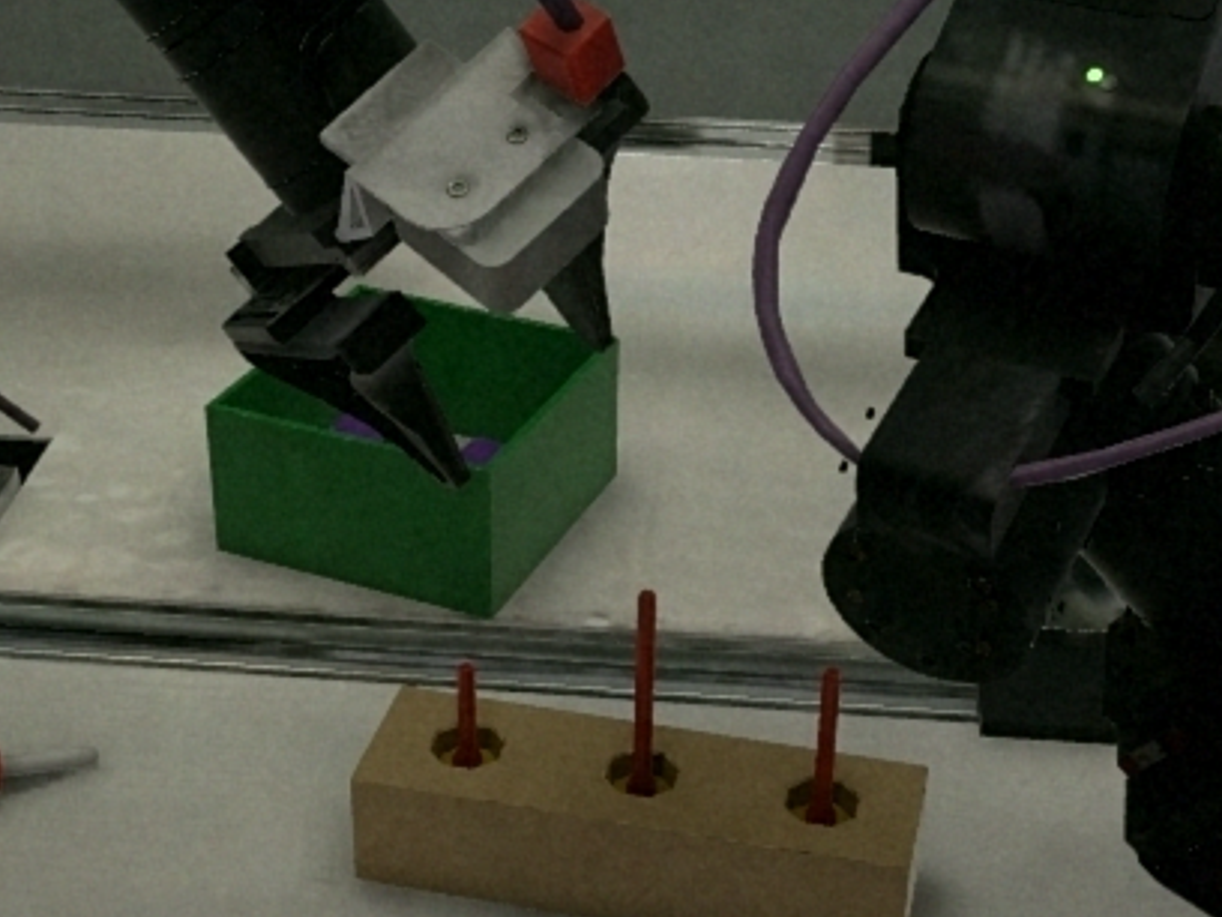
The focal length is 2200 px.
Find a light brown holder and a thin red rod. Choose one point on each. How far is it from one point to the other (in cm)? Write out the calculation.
Light brown holder: at (750, 876), depth ≈ 72.7 cm
Thin red rod: at (819, 813), depth ≈ 73.8 cm
Difference across the image ≈ 3.0 cm
Depth difference = 73.8 − 72.7 = 1.1 cm
Total distance = √(difference across the image² + depth difference²) = √(3.0² + 1.1²) = 3.2 cm
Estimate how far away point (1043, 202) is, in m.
0.536
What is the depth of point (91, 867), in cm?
76.9
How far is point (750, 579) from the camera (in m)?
0.929
